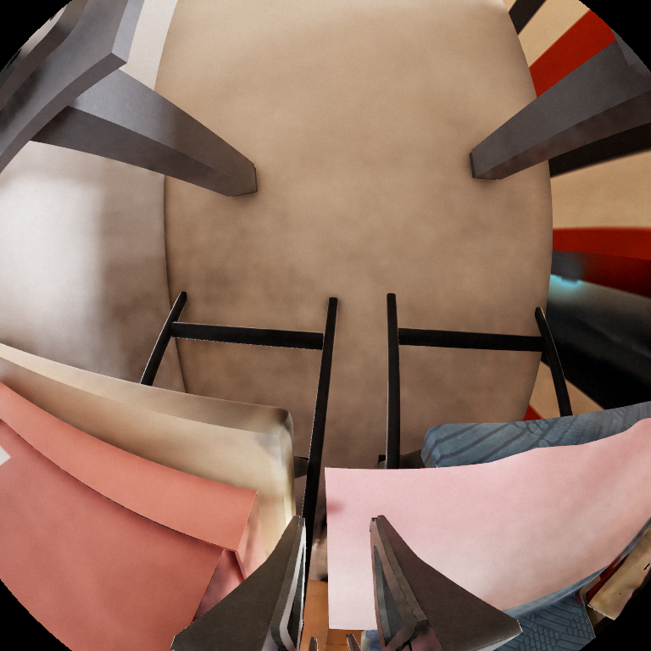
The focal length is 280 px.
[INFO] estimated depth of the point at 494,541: 11.6 centimetres.
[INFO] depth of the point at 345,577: 13.6 centimetres.
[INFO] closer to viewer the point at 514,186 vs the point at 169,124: The point at 169,124.
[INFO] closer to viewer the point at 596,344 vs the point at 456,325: The point at 596,344.
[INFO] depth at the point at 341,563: 13.0 centimetres.
